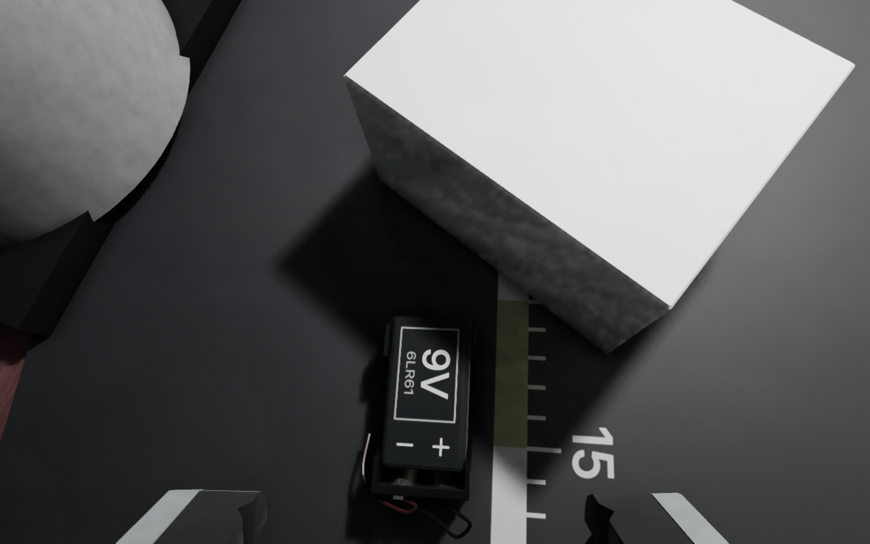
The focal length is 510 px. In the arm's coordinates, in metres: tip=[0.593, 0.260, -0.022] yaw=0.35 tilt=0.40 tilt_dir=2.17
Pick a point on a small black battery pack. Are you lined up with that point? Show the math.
Small black battery pack: at (426, 410)
Going straight down, the gripper lands at: (450, 485)
Offset right in the picture ≈ -0.007 m
Offset up in the picture ≈ 0.022 m
Picture right, in the arm's axes = (cos(yaw), sin(yaw)) = (cos(0.35), sin(0.35)) = (0.939, 0.343)
Picture up, in the arm's axes = (-sin(yaw), cos(yaw)) = (-0.343, 0.939)
Move = offset right × picture right + offset up × picture up = -0.007 × (0.939, 0.343) + 0.022 × (-0.343, 0.939) = (-0.014, 0.018) m
Target = tip + move = (0.593, 0.260) + (-0.014, 0.018) = (0.579, 0.278) m
Distance to move = √((-0.014)² + 0.018²) = 0.023 m
Lined up (within 0.02 m)? 0.023 ≥ 0.02, so no
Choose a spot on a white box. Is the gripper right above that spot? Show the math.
White box: at (601, 162)
Going straight down, the gripper lands at: (450, 485)
Offset right in the picture ≈ 0.041 m
Offset up in the picture ≈ 0.081 m
Picture right, in the arm's axes = (cos(yaw), sin(yaw)) = (cos(0.35), sin(0.35)) = (0.939, 0.343)
Picture up, in the arm's axes = (-sin(yaw), cos(yaw)) = (-0.343, 0.939)
Move = offset right × picture right + offset up × picture up = 0.041 × (0.939, 0.343) + 0.081 × (-0.343, 0.939) = (0.011, 0.090) m
Target = tip + move = (0.593, 0.260) + (0.011, 0.090) = (0.604, 0.350) m
Distance to move = √(0.011² + 0.090²) = 0.091 m
Lined up (within 0.02 m)? 0.091 ≥ 0.02, so no
